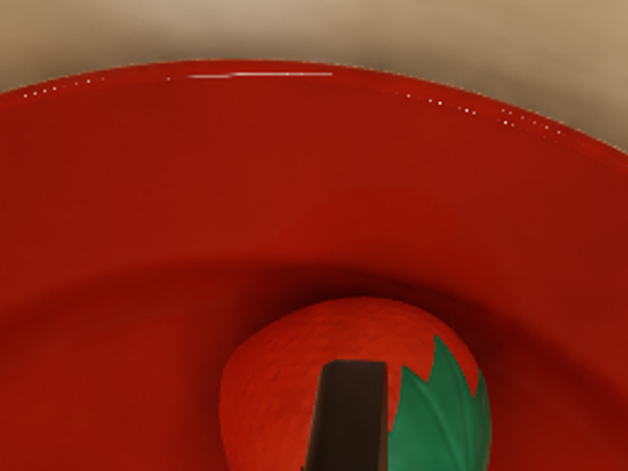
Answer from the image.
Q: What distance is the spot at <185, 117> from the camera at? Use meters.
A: 0.23 m.
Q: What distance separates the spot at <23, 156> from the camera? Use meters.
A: 0.24 m.
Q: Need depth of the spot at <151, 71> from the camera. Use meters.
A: 0.23 m.
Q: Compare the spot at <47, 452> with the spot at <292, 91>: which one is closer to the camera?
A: The spot at <292, 91>.
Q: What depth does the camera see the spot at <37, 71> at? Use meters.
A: 0.26 m.
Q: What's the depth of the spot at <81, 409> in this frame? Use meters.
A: 0.27 m.
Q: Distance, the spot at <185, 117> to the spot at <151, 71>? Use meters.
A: 0.01 m.
